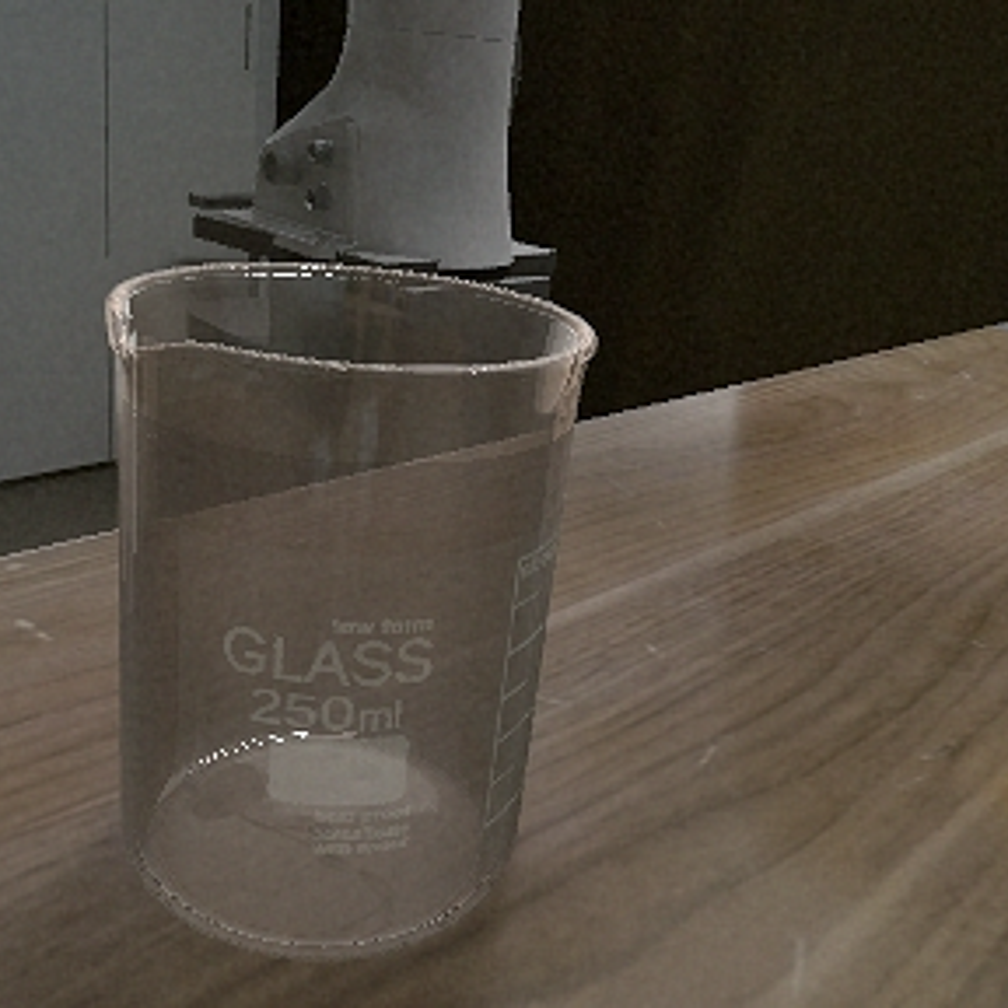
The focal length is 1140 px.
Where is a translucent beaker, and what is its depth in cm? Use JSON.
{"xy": [292, 810], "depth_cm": 16.1}
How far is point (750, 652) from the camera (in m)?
0.287
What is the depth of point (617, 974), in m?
0.179
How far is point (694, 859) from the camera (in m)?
0.207
